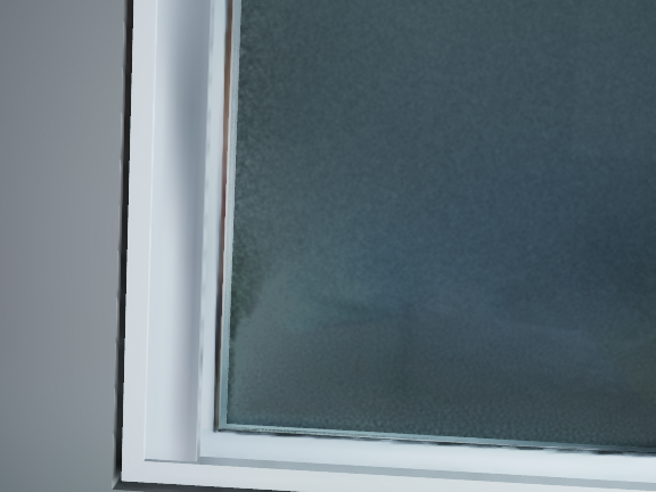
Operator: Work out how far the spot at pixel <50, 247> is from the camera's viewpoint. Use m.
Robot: That's 1.41 meters.
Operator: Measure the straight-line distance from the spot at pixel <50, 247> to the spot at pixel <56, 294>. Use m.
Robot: 0.05 meters or so.
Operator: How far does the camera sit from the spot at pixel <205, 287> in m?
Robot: Estimated at 1.45 meters.
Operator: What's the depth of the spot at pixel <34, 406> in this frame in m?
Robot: Looks like 1.43 meters.
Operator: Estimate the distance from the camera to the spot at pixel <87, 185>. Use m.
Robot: The camera is 1.40 meters from the spot at pixel <87, 185>.
